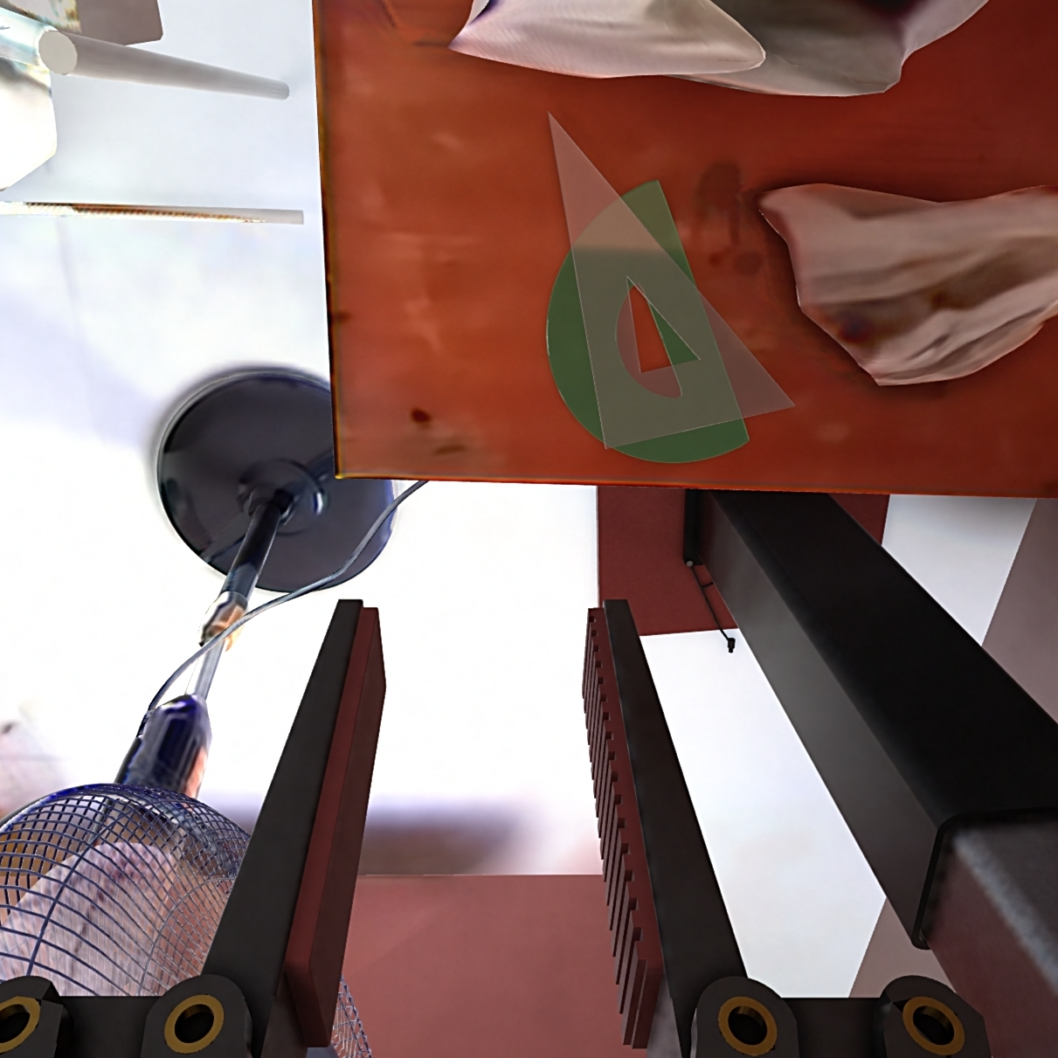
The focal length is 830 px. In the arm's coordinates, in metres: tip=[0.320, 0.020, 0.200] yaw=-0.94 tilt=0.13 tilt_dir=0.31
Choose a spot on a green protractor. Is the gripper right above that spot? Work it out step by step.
Green protractor: at (577, 376)
Going straight down, the gripper lands at: (472, 399)
Gap right in the picture ≈ 0.039 m
Gap up in the picture ≈ 0.009 m
Picture right, in the arm's axes = (cos(yaw), sin(yaw)) = (cos(-0.94), sin(-0.94)) = (0.590, -0.808)
Picture up, in the arm's axes = (-sin(yaw), cos(yaw)) = (0.808, 0.590)
Move = gap right × picture right + gap up × picture up = 0.039 × (0.590, -0.808) + 0.009 × (0.808, 0.590) = (0.030, -0.026) m
Target = tip + move = (0.320, 0.020) + (0.030, -0.026) = (0.350, -0.006) m
Length of the move = √(0.030² + (-0.026)²) = 0.040 m
Lined up (within 0.02 m)? 0.040 ≥ 0.02, so no
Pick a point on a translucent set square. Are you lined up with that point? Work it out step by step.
Translucent set square: at (607, 321)
Going straight down, the gripper lands at: (472, 399)
Gap right in the picture ≈ 0.048 m
Gap up in the picture ≈ 0.028 m
Picture right, in the arm's axes = (cos(yaw), sin(yaw)) = (cos(-0.94), sin(-0.94)) = (0.590, -0.808)
Picture up, in the arm's axes = (-sin(yaw), cos(yaw)) = (0.808, 0.590)
Move = gap right × picture right + gap up × picture up = 0.048 × (0.590, -0.808) + 0.028 × (0.808, 0.590) = (0.051, -0.022) m
Target = tip + move = (0.320, 0.020) + (0.051, -0.022) = (0.371, -0.002) m
Length of the move = √(0.051² + (-0.022)²) = 0.056 m
Lined up (within 0.02 m)? 0.056 ≥ 0.02, so no
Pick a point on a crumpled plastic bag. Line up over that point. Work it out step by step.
Crumpled plastic bag: at (971, 261)
Going straight down, the gripper lands at: (472, 399)
Gap right in the picture ≈ 0.148 m
Gap up in the picture ≈ 0.054 m
Picture right, in the arm's axes = (cos(yaw), sin(yaw)) = (cos(-0.94), sin(-0.94)) = (0.590, -0.808)
Picture up, in the arm's axes = (-sin(yaw), cos(yaw)) = (0.808, 0.590)
Move = gap right × picture right + gap up × picture up = 0.148 × (0.590, -0.808) + 0.054 × (0.808, 0.590) = (0.131, -0.088) m
Target = tip + move = (0.320, 0.020) + (0.131, -0.088) = (0.451, -0.068) m
Length of the move = √(0.131² + (-0.088)²) = 0.158 m
Lined up already (within 0.02 m)? 0.158 ≥ 0.02, so no
